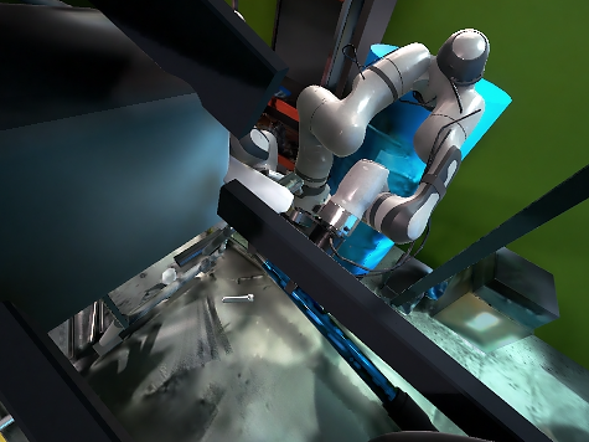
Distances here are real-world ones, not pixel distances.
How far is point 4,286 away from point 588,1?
1.781 m

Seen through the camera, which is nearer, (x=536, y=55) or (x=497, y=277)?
(x=536, y=55)

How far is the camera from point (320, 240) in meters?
0.567

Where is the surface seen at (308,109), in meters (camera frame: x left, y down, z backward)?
(-0.038, -0.297, -0.669)

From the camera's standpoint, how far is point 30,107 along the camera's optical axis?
182 millimetres

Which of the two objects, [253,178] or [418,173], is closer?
[253,178]

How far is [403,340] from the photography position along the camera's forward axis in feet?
0.901

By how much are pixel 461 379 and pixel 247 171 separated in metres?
0.377

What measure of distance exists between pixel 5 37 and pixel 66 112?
14.2 centimetres

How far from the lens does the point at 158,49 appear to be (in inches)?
10.08

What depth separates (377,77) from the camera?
0.620 meters

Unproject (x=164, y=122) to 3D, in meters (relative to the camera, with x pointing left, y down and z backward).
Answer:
(0.128, -0.098, -0.250)

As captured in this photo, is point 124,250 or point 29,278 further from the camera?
point 124,250

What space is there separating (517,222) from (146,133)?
36.7 cm

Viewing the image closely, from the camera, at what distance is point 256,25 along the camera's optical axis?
176.0 cm

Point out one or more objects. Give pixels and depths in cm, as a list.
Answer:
- dark grey box (500, 277): 128.3 cm

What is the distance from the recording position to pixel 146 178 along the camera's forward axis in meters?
0.270

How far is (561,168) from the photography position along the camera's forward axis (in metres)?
1.208
